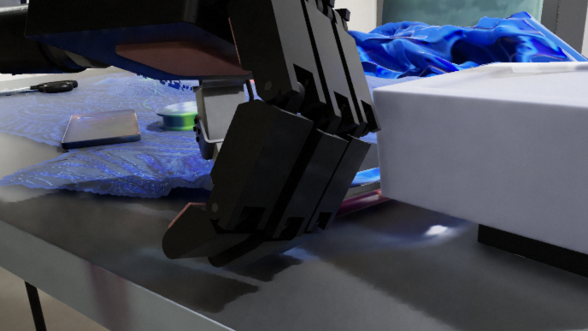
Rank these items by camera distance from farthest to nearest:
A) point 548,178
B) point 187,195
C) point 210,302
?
1. point 187,195
2. point 210,302
3. point 548,178

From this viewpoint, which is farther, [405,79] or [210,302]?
[405,79]

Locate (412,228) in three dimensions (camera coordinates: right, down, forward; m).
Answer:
(0.079, 0.042, 0.336)

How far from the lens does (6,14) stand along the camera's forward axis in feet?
1.19

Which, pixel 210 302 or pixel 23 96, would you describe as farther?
pixel 23 96

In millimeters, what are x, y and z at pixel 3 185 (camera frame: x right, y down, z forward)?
(-262, 18, 461)

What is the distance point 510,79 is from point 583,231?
14.8cm

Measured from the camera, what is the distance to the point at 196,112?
625 millimetres

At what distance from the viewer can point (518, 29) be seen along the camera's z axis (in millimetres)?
875

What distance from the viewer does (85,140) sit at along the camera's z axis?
0.56m

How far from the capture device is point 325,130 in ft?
0.80

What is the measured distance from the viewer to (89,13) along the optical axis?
0.27m

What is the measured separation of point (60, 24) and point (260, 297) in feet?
0.60

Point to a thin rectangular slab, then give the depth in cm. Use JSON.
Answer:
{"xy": [116, 123], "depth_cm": 63.9}

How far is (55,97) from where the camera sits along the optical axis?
3.003ft

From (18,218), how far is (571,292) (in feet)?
1.23

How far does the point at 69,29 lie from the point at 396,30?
93.4cm

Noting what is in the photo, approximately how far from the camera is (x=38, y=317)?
155.1 centimetres
